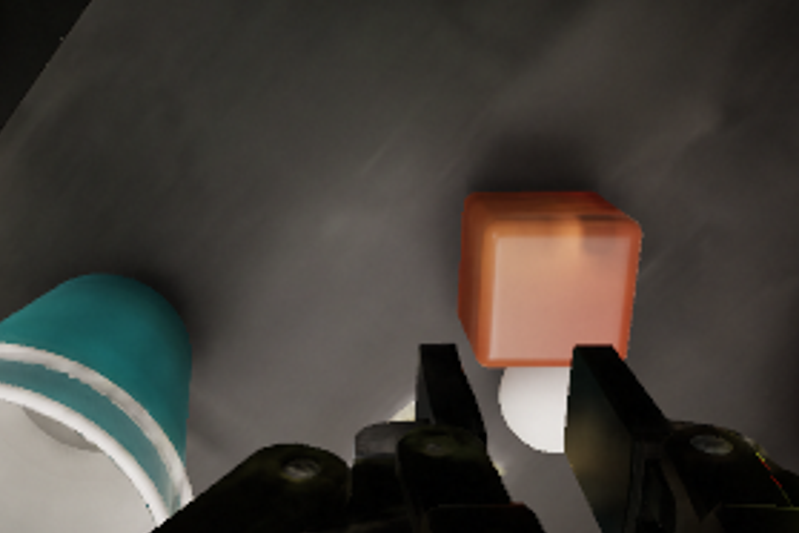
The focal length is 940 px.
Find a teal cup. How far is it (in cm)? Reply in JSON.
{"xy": [84, 322], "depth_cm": 26.9}
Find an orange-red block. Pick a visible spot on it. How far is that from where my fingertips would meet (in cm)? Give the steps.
Where the fingertips would meet: pixel (512, 394), depth ≈ 16.9 cm
Orange-red block: pixel (571, 296), depth ≈ 28.2 cm
Ahead = object depth − fingertip depth = 28.2 − 16.9 = 11.3 cm
Right of the fingertips ≈ 4.2 cm
Down from the fingertips ≈ -2.4 cm
Distance = √(ahead² + right² + down²) = √(11.3² + 4.2² + (-2.4)²) = 12.3 cm
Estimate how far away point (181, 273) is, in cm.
33.6
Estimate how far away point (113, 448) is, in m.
0.207
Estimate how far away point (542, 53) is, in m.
0.305
